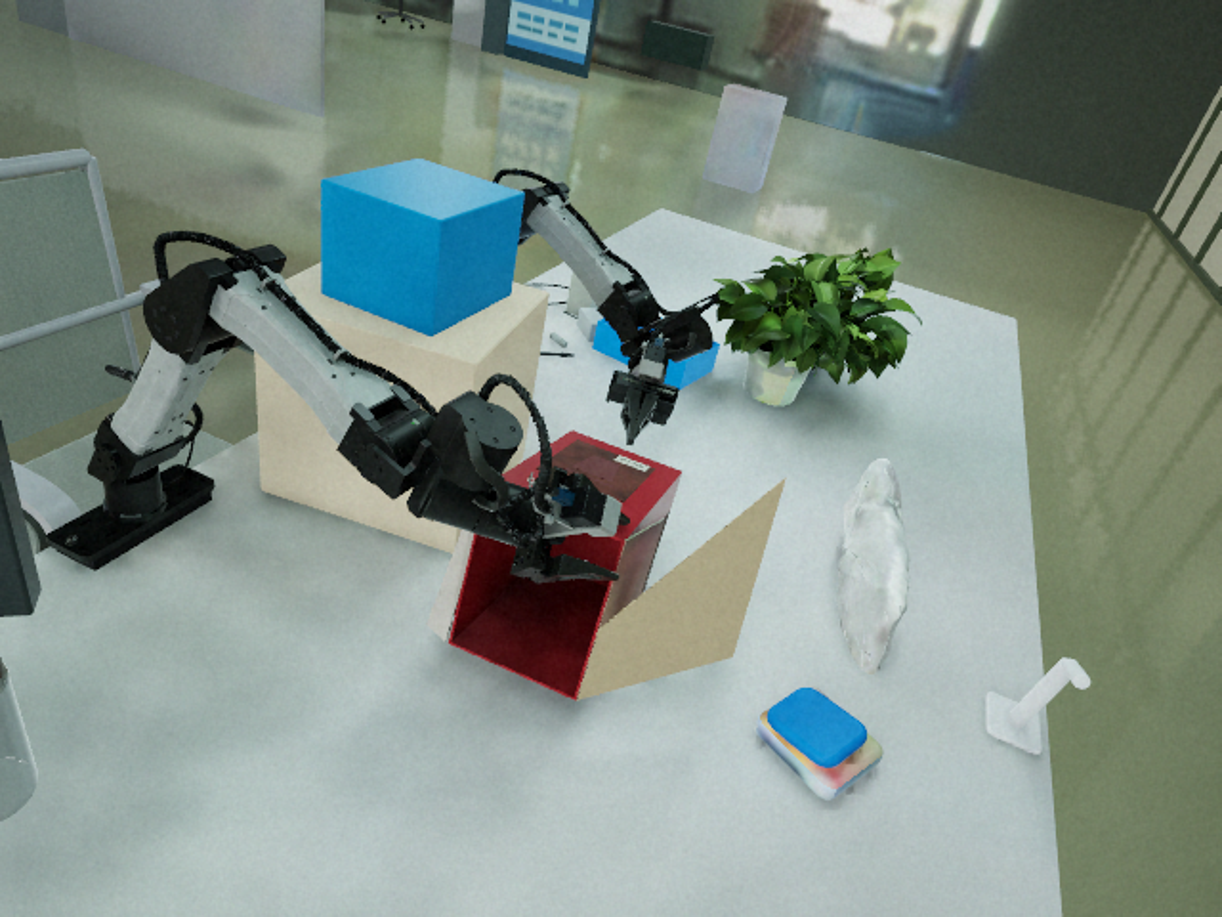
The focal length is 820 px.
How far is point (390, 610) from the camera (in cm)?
102.3
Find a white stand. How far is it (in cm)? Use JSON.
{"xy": [1014, 719], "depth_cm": 104.2}
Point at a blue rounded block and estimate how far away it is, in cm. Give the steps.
Pixel: (821, 747)
Edges: (790, 768), (846, 712)
Size in pixels = √((846 - 790)² + (768 - 712)²) = 79 px
Actual size ≈ 9.3 cm
Distance = focal length × actual size / size in pixels = 820 × 9.3 / 79 = 96.5 cm
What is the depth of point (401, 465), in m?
0.747
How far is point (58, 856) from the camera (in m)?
0.708
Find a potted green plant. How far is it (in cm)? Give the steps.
Pixel: (789, 327)
Edges: (727, 345), (899, 298)
Size in pixels = √((899 - 727)² + (345 - 298)²) = 178 px
Actual size ≈ 36.8 cm
Distance = focal length × actual size / size in pixels = 820 × 36.8 / 178 = 169.5 cm
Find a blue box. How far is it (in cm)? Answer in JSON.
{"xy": [428, 243], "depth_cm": 95.3}
